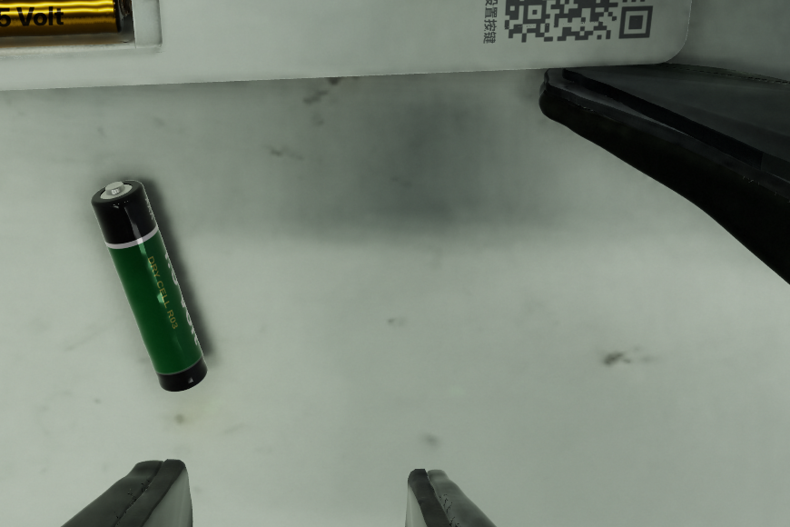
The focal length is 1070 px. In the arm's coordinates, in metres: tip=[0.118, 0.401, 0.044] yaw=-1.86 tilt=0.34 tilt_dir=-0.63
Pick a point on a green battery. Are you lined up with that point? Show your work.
Green battery: pixel (128, 254)
Going straight down, the gripper lands at: (262, 224)
Error right in the picture ≈ -0.025 m
Error up in the picture ≈ 0.000 m
Picture right, in the arm's axes = (cos(yaw), sin(yaw)) = (cos(-1.86), sin(-1.86)) = (-0.285, -0.958)
Picture up, in the arm's axes = (-sin(yaw), cos(yaw)) = (0.958, -0.285)
Move = error right × picture right + error up × picture up = -0.025 × (-0.285, -0.958) + 0.000 × (0.958, -0.285) = (0.007, 0.024) m
New position = tip + move = (0.118, 0.401) + (0.007, 0.024) = (0.125, 0.425) m
Distance to move = √(0.007² + 0.024²) = 0.025 m
Lined up (within 0.02 m)? 0.025 ≥ 0.02, so no
